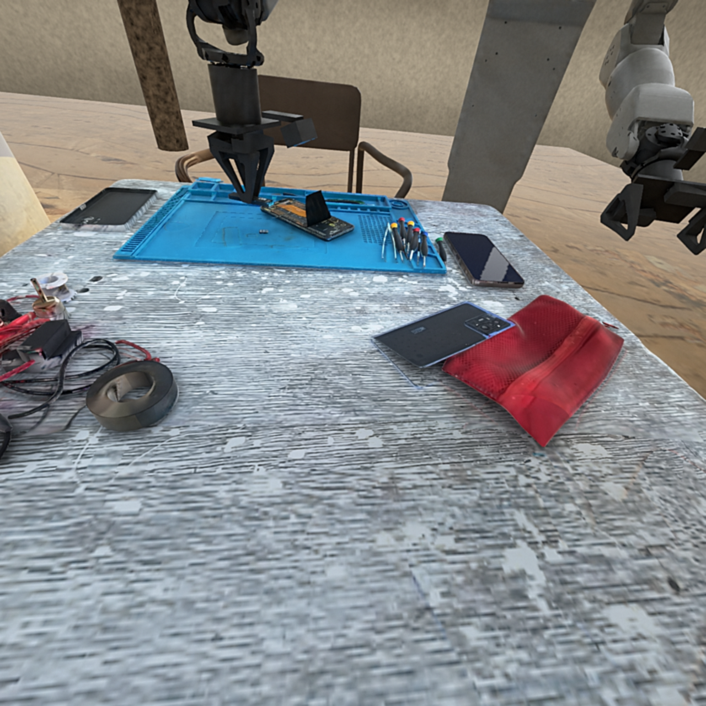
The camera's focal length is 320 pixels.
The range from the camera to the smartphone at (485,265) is 49.4 cm.
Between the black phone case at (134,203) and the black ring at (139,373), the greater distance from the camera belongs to the black phone case.
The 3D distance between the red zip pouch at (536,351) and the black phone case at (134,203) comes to 67.9 cm.
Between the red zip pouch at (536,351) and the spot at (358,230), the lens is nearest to the red zip pouch at (536,351).
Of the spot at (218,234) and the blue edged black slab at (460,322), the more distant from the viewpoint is the spot at (218,234).
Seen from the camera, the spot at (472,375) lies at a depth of 30.3 cm.
